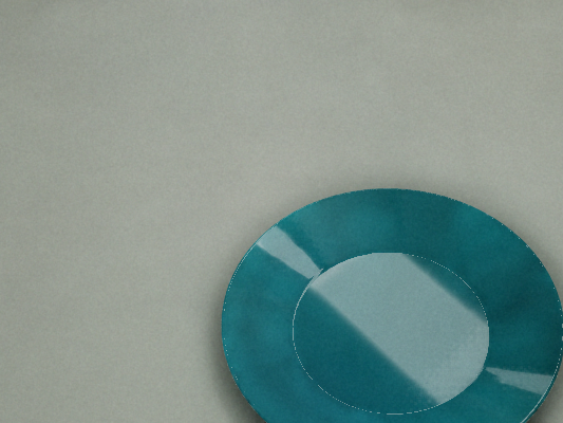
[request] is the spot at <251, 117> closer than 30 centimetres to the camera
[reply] no
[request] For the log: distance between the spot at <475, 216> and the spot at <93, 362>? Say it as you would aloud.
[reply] thirteen centimetres
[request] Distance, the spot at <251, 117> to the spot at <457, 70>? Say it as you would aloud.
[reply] eight centimetres
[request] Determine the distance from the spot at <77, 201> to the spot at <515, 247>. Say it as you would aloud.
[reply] fourteen centimetres
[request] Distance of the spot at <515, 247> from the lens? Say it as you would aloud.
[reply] thirty-six centimetres
